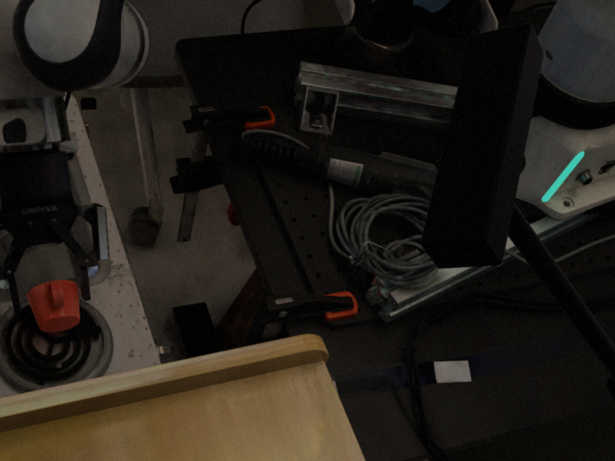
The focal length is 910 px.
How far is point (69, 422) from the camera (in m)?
0.52
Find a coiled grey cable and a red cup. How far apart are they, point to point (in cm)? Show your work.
Coiled grey cable: pixel (408, 268), depth ~ 89.8 cm
Red cup: pixel (63, 305), depth ~ 97.3 cm
Difference in the image plane ~ 36.1 cm
Depth difference = 97.3 - 89.8 = 7.5 cm
Total distance = sqrt(difference in the image plane**2 + depth difference**2) = sqrt(36.1**2 + 7.5**2) = 36.9 cm
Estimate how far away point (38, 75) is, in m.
0.83
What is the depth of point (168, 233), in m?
1.83
